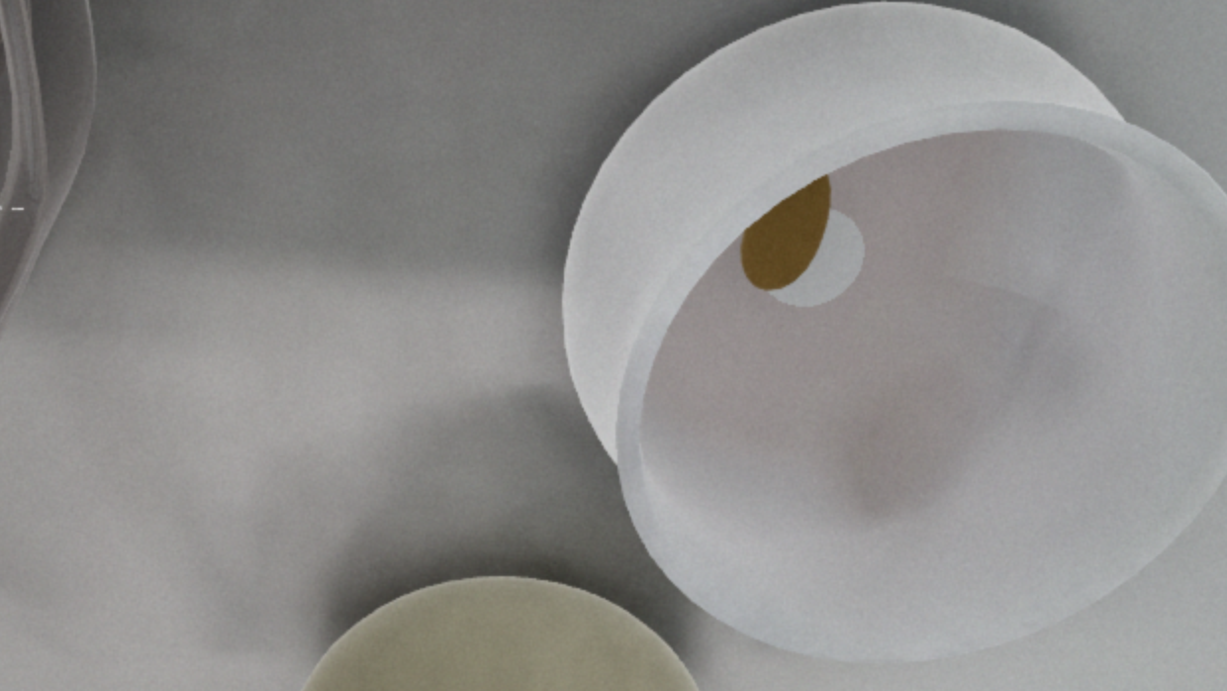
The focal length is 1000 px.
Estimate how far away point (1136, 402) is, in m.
0.124
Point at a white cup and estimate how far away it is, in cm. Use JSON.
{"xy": [828, 482], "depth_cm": 15.9}
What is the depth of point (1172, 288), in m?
0.115
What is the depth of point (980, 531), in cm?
13.7
